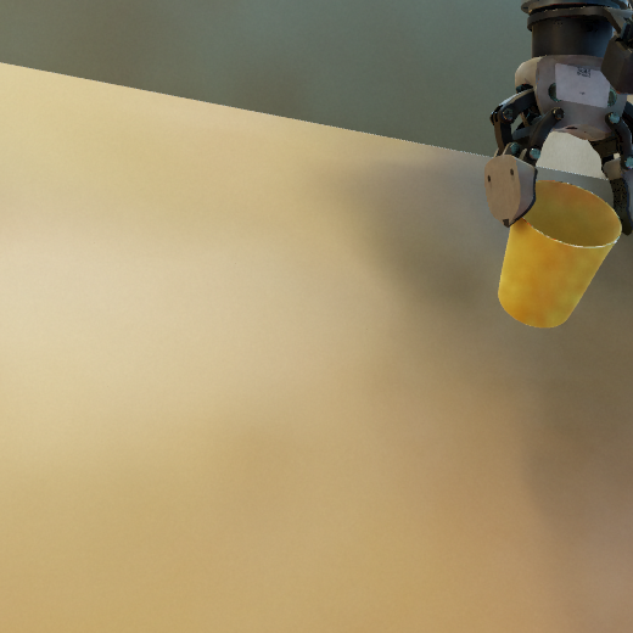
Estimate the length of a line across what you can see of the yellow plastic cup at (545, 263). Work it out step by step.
Actual size ≈ 10.5 cm
Edge pixels: (515, 318), (587, 191)
Size in the image = √((587 − 515)² + (318 − 191)²) = 146 px
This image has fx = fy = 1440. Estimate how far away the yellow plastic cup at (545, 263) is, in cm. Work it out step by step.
Depth = focal length × actual size ÷ size in the image = 1440 × 10.5 ÷ 146 = 103.6 cm
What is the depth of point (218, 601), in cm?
86.2
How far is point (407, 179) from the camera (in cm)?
127.5
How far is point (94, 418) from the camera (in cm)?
95.3
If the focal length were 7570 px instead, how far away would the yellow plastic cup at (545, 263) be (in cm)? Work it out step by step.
Depth = focal length × actual size ÷ size in the image = 7570 × 10.5 ÷ 146 = 544.4 cm
